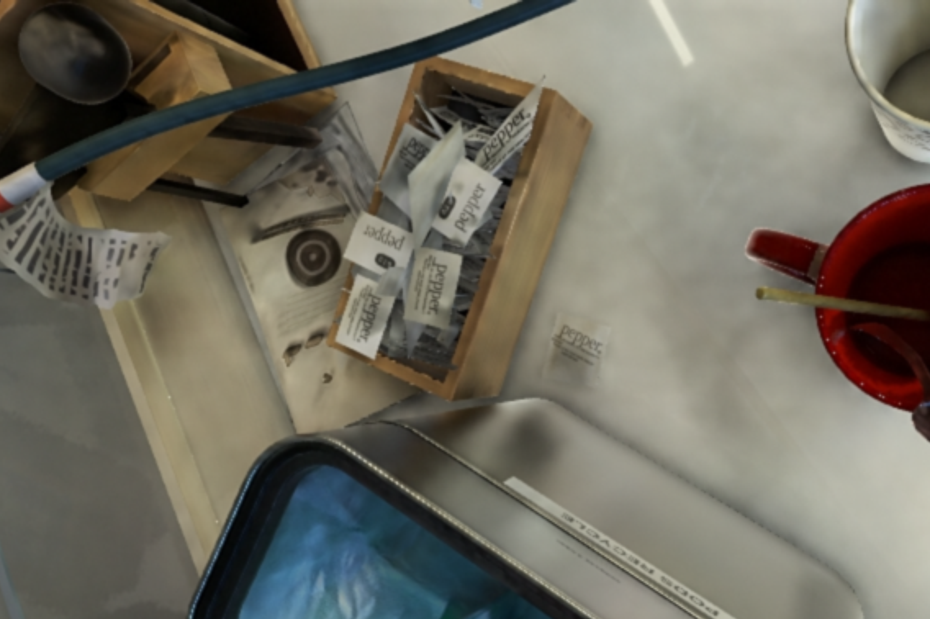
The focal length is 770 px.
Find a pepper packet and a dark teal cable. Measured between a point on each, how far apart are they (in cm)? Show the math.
Pepper packet: pixel (356, 326), depth ≈ 42.5 cm
Dark teal cable: pixel (54, 164), depth ≈ 30.0 cm
Difference across the image ≈ 10.2 cm
Depth difference = 42.5 − 30.0 = 12.5 cm
Distance = √(difference across the image² + depth difference²) = √(10.2² + 12.5²) = 16.1 cm
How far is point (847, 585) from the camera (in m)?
0.403
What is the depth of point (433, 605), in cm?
36.5
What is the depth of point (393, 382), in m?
0.493
